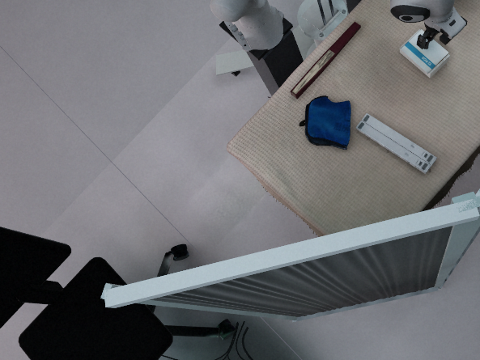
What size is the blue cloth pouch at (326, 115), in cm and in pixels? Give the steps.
Real size ≈ 15.5 cm
Edges: (322, 145), (329, 99)
Apparent size = √((329 − 322)² + (145 − 99)²) = 47 px
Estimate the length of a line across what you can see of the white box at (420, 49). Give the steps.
Real size ≈ 14.0 cm
Edges: (408, 39), (441, 67)
Apparent size = √((441 − 408)² + (67 − 39)²) = 43 px
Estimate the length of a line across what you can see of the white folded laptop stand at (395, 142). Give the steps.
Real size ≈ 26.1 cm
Edges: (361, 120), (431, 165)
Apparent size = √((431 − 361)² + (165 − 120)²) = 83 px
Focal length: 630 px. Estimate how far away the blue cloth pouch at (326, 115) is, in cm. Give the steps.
Distance = focal length × real size ÷ apparent size = 630 × 15.5 ÷ 47 = 207.8 cm
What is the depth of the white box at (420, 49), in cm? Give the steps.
Distance = focal length × real size ÷ apparent size = 630 × 14.0 ÷ 43 = 205.1 cm
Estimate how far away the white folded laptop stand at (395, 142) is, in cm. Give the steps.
Distance = focal length × real size ÷ apparent size = 630 × 26.1 ÷ 83 = 198.1 cm
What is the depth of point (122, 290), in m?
0.899
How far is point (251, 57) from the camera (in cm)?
233.4
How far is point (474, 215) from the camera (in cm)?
84.3
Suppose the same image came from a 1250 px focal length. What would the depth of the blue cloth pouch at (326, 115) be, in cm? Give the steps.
Distance = focal length × real size ÷ apparent size = 1250 × 15.5 ÷ 47 = 412.2 cm
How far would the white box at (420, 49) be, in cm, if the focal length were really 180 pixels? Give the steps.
Distance = focal length × real size ÷ apparent size = 180 × 14.0 ÷ 43 = 58.6 cm
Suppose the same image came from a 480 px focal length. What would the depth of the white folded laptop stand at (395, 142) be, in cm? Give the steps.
Distance = focal length × real size ÷ apparent size = 480 × 26.1 ÷ 83 = 150.9 cm
